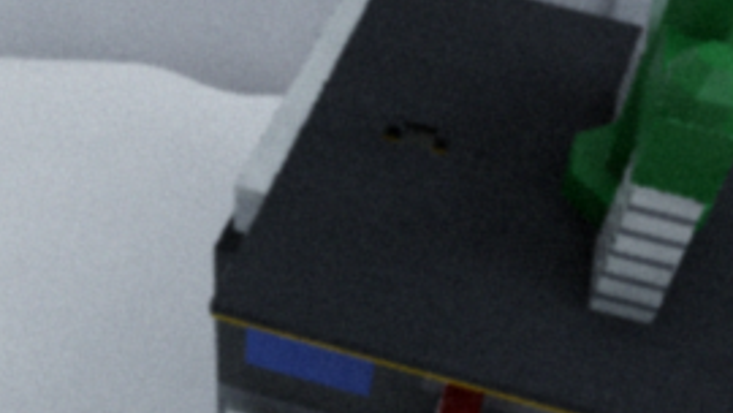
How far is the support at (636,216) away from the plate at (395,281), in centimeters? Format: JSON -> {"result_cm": 4.5}
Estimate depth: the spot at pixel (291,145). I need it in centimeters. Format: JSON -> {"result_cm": 20.3}
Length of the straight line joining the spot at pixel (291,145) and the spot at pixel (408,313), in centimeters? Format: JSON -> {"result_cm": 5.2}
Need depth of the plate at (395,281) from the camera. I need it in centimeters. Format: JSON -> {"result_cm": 17.5}
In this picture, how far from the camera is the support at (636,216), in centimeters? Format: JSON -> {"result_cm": 16.2}
